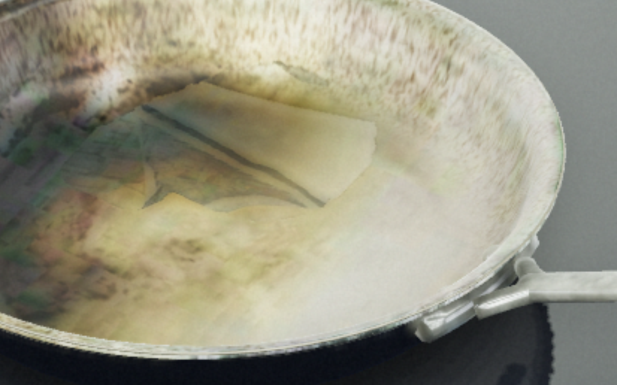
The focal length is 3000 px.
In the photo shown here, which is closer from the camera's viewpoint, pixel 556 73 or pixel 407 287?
pixel 407 287

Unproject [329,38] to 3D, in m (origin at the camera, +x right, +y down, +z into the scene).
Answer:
(0.007, -0.048, 0.939)

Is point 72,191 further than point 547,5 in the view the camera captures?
No

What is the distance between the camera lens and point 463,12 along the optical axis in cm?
99.1

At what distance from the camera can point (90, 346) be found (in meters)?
0.779

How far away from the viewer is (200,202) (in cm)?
89.4

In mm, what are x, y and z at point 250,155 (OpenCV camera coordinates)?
(-18, -11, 915)

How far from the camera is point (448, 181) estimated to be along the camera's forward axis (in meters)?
0.900

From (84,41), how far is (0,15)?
0.098 ft

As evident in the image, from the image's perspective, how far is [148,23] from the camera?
37.12 inches

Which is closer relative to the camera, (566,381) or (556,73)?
(566,381)

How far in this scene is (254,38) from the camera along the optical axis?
0.945m

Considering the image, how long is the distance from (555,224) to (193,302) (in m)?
0.114

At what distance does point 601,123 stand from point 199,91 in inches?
4.96

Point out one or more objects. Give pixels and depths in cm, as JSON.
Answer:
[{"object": "pan", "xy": [241, 141], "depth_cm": 92.2}]

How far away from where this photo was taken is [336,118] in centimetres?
93.1

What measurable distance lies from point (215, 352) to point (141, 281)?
0.090 metres

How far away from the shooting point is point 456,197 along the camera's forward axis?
0.893m
